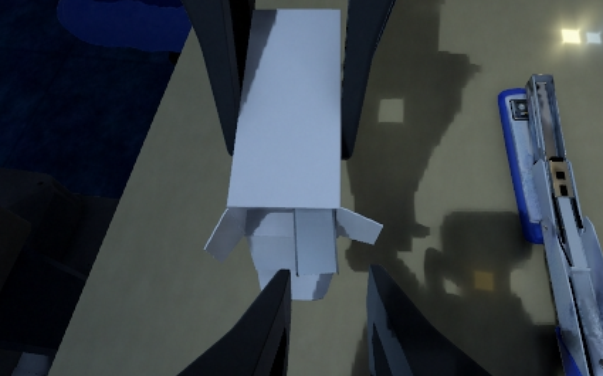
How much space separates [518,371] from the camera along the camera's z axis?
0.763ft

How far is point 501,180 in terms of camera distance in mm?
287

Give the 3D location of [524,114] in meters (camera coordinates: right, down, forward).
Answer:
(0.164, -0.054, 0.299)

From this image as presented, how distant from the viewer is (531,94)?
0.283m

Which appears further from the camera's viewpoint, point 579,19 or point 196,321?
point 579,19

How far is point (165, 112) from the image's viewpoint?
33.1 cm

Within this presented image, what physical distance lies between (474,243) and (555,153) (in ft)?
0.261

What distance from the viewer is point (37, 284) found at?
558mm

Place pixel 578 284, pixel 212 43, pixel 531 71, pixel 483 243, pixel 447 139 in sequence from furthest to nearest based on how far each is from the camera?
1. pixel 531 71
2. pixel 447 139
3. pixel 483 243
4. pixel 578 284
5. pixel 212 43

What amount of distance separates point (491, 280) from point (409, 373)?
222mm

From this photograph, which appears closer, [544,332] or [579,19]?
[544,332]

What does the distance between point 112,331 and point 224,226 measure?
187mm

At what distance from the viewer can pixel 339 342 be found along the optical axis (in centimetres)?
24.5

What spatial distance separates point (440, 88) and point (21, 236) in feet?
1.627

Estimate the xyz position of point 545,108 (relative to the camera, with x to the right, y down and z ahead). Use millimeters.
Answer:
(168, -54, 278)

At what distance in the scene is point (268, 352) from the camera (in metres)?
0.077

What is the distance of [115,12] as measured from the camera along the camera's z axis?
802 millimetres
